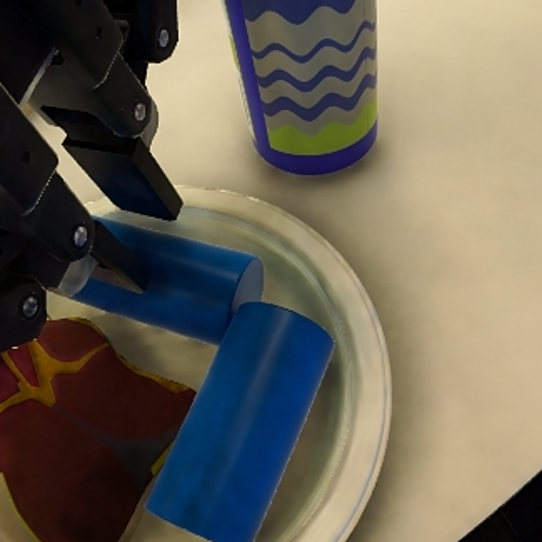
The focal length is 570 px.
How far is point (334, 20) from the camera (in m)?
0.156
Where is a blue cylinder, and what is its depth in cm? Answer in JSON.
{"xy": [249, 441], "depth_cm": 13.0}
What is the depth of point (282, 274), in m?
0.180
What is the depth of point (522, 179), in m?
0.200
